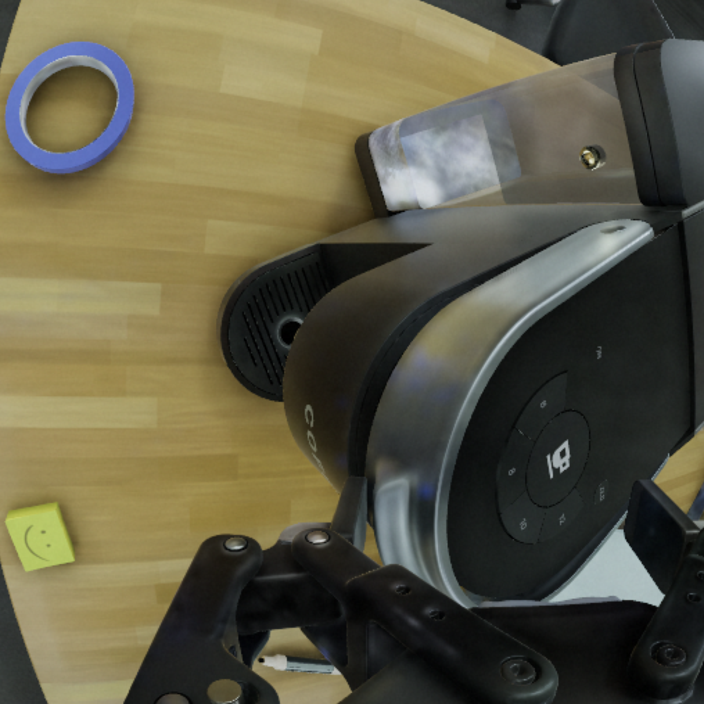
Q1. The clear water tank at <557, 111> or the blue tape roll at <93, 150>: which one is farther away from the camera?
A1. blue tape roll

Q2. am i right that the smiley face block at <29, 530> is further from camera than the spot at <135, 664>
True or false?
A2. False.

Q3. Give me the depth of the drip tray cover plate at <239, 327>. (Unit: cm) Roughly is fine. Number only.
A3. 39

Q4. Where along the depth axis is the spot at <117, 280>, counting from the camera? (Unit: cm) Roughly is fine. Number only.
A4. 37

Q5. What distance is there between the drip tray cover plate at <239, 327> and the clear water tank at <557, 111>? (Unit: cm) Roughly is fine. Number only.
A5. 27

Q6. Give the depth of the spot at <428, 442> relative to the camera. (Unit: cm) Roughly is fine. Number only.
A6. 13

